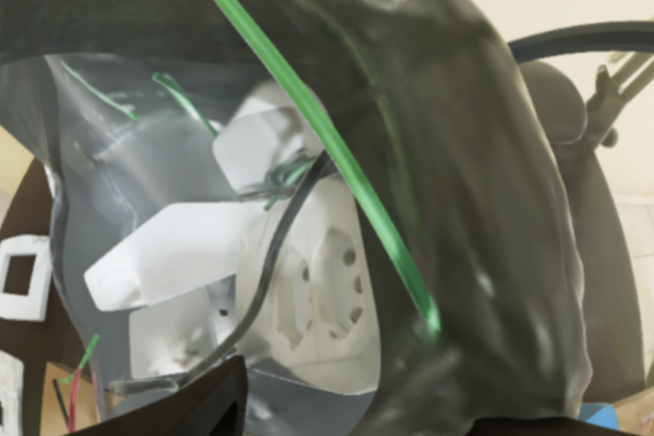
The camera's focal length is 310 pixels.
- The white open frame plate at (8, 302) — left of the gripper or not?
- Yes.
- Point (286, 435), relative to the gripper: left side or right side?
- Left.
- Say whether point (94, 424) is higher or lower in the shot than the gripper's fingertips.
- Lower.
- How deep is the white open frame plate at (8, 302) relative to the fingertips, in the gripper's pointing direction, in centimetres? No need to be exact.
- About 8 cm.
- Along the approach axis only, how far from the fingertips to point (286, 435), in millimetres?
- About 24 mm.
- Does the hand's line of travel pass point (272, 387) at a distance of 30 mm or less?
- No.
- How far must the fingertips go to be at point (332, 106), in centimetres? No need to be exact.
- About 8 cm.
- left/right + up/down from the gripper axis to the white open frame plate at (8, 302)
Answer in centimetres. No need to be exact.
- Left: 29 cm, down: 5 cm.
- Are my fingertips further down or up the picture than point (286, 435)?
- Up.
